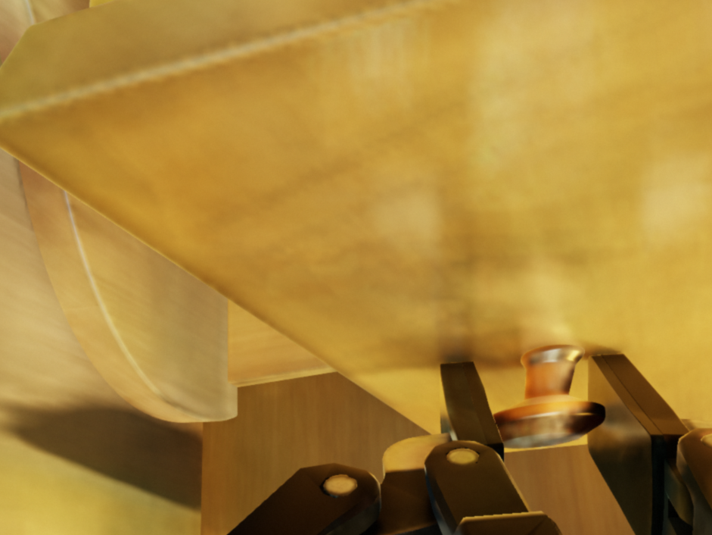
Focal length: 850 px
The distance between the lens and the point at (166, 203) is 103mm.
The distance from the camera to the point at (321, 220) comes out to 109mm.
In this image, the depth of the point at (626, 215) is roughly 110mm.
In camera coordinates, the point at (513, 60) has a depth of 79mm.
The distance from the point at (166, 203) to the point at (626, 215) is 58mm.
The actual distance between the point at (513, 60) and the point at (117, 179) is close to 46mm.
